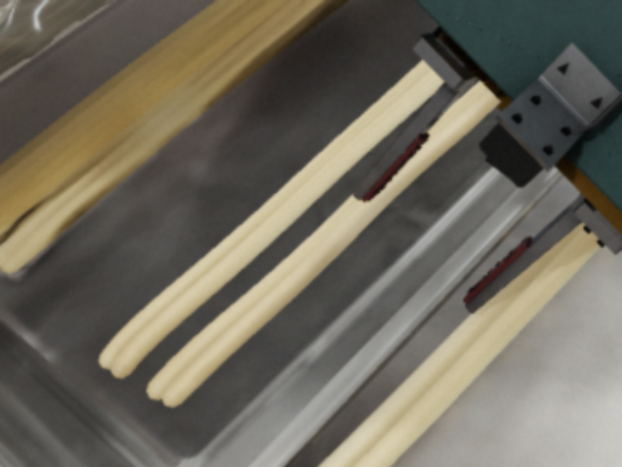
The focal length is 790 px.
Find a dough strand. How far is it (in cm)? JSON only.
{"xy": [568, 257], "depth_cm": 38.1}
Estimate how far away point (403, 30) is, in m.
0.53
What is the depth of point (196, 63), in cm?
53.0
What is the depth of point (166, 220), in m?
0.46
